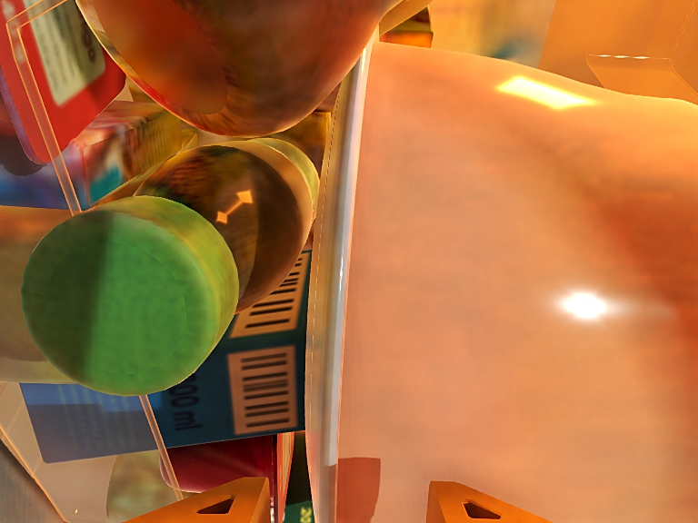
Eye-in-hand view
Does the TCP fall short of the spot at pixel (572, 122) after 3 inches along its heading? (Y/N)
N
how far is the spot at pixel (260, 194) off the gripper centerline, left or right?
0.8 inches to the left
need the TCP aimed at the spot at pixel (260, 194), camera frame up or down?
up
How much left-right adjustment before the fingers are lined up with the spot at pixel (572, 122)?
1.9 inches to the right
Looking at the image, does the spot at pixel (496, 319) sit to the right of the end effector? (Y/N)
Y
